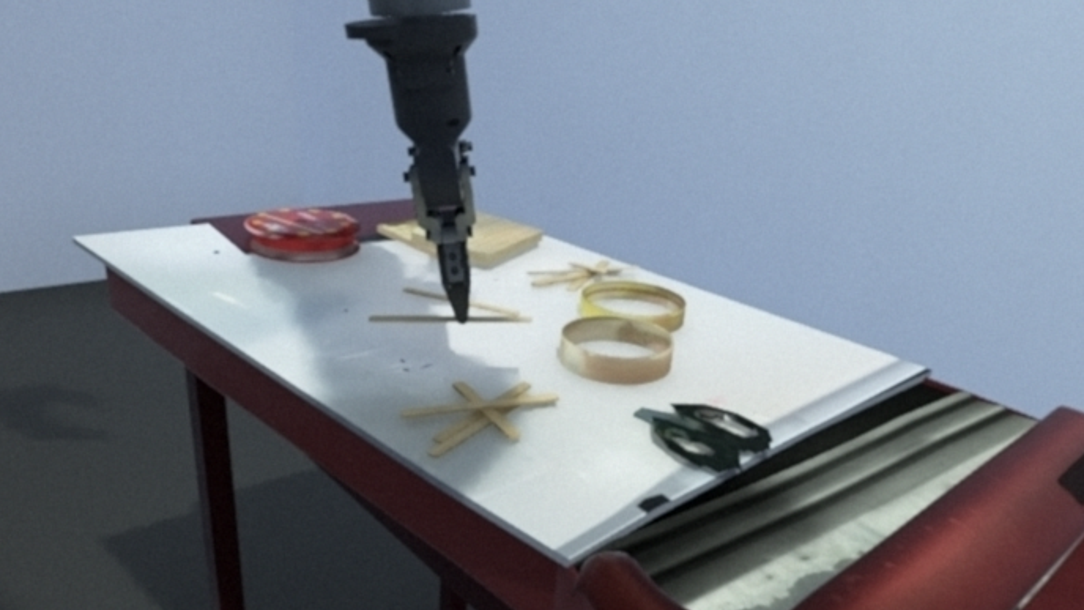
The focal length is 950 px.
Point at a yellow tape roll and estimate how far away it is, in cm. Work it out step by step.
Location: (635, 289)
Edge pixels: (581, 293), (685, 312)
Size in pixels = sqrt((685 - 581)^2 + (312 - 293)^2) = 106 px
Real size: about 9.8 cm
Distance from the camera = focal length * real size / size in pixels = 950 * 9.8 / 106 = 87.8 cm
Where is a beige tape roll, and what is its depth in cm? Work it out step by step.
Location: (596, 327)
Edge pixels: (559, 349), (674, 349)
Size in pixels = 674 - 559 = 115 px
Real size: about 8.9 cm
Distance from the camera = focal length * real size / size in pixels = 950 * 8.9 / 115 = 73.5 cm
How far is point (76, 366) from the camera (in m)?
2.203
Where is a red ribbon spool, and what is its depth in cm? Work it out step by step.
Location: (279, 226)
Edge pixels: (253, 236), (354, 236)
Size in pixels = 354 - 253 = 101 px
Real size: about 9.3 cm
Distance from the camera = focal length * real size / size in pixels = 950 * 9.3 / 101 = 87.5 cm
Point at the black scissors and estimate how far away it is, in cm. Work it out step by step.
Location: (725, 440)
Edge pixels: (633, 416), (760, 452)
Size in pixels = sqrt((760 - 633)^2 + (452 - 416)^2) = 132 px
Real size: about 9.5 cm
Distance from the camera = focal length * real size / size in pixels = 950 * 9.5 / 132 = 68.4 cm
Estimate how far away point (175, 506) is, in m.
1.738
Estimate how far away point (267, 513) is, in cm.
175.0
